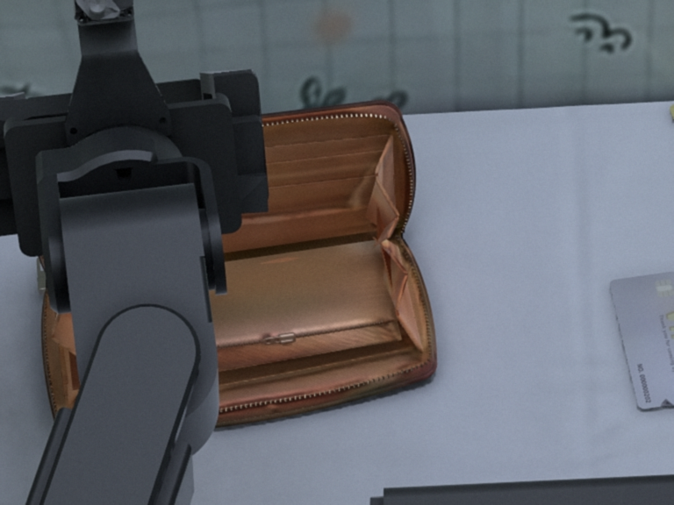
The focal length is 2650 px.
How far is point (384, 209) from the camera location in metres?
1.341

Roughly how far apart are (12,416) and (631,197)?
34.6 centimetres

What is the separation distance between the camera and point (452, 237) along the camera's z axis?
1.400 m

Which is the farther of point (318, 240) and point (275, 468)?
point (318, 240)

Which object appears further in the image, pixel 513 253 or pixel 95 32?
pixel 513 253

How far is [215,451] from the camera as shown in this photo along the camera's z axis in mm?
1318

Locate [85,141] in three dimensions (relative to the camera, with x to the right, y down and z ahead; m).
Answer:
(-0.110, -0.049, 1.158)

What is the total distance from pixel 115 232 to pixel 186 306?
0.145 feet

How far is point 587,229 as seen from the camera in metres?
1.396

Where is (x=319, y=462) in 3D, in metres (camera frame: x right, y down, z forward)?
(-0.008, 0.104, 1.308)

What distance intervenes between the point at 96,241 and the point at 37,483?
107mm

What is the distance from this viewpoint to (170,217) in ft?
3.609

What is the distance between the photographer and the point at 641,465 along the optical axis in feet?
4.232

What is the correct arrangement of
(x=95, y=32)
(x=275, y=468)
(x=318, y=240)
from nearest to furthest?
1. (x=95, y=32)
2. (x=275, y=468)
3. (x=318, y=240)

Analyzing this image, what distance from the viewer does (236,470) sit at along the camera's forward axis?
4.297 ft

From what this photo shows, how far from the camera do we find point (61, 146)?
118.4 cm

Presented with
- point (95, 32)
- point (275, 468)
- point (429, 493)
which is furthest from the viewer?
point (275, 468)

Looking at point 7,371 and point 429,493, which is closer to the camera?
point 429,493

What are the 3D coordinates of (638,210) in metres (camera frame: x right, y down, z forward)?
(0.160, -0.022, 1.401)

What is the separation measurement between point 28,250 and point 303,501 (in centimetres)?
19.6

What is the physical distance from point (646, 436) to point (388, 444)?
127mm

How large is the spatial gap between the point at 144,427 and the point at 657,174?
1.490ft

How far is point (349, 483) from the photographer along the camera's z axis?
4.259ft
